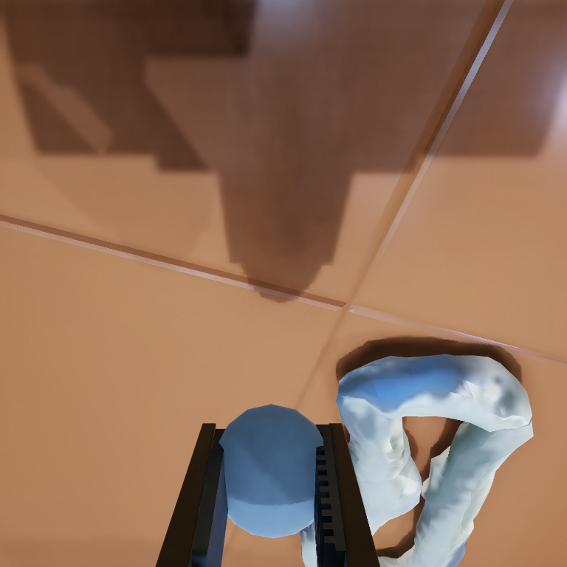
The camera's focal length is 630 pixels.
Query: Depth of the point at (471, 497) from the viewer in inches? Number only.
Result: 10.9
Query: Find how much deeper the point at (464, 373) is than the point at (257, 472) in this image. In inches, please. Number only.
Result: 3.5
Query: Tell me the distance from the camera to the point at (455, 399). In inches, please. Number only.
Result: 9.5
